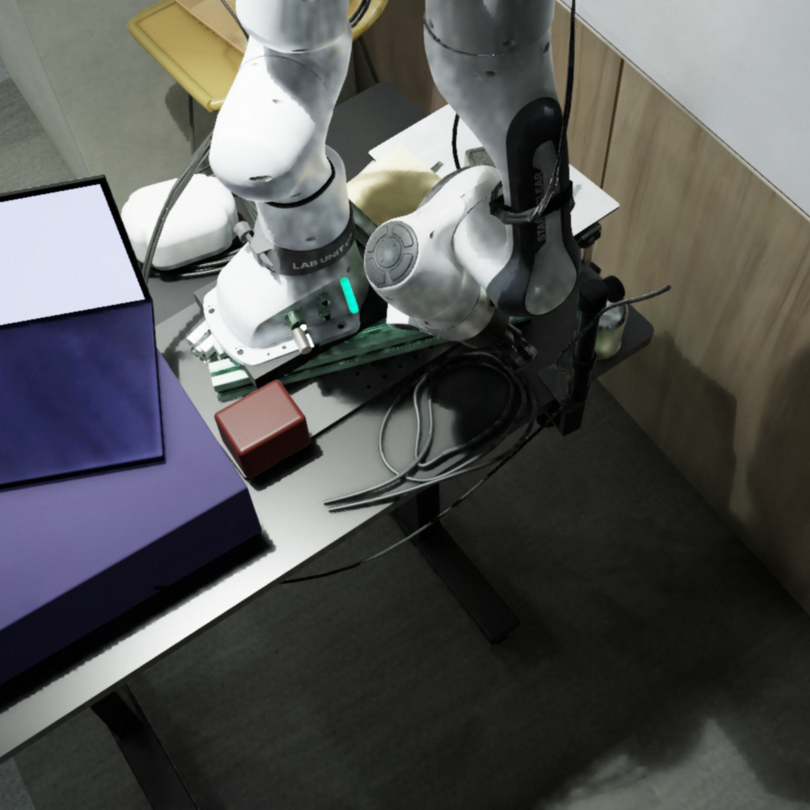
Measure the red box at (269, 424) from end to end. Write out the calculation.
Real size ≈ 10.3 cm
Edges: (228, 448), (298, 408)
Size in the image = √((298 − 228)² + (448 − 408)²) = 81 px
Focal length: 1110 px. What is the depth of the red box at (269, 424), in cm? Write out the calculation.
Depth = focal length × real size ÷ size in the image = 1110 × 10.3 ÷ 81 = 141.1 cm
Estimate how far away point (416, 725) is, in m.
2.173
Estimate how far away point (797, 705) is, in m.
2.102
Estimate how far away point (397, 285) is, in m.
1.135
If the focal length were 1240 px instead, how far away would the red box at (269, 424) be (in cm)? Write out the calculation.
Depth = focal length × real size ÷ size in the image = 1240 × 10.3 ÷ 81 = 157.7 cm
